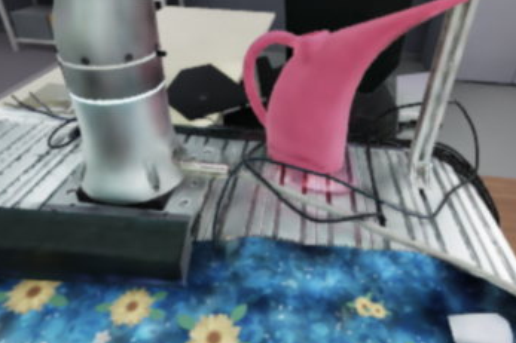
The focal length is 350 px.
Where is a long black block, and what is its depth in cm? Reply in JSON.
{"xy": [107, 259], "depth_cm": 40.7}
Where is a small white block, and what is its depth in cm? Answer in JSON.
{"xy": [479, 340], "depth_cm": 37.5}
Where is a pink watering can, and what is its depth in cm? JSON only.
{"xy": [318, 146], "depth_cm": 59.8}
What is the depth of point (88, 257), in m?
0.407
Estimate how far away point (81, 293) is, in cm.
42.4
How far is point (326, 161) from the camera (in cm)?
61.5
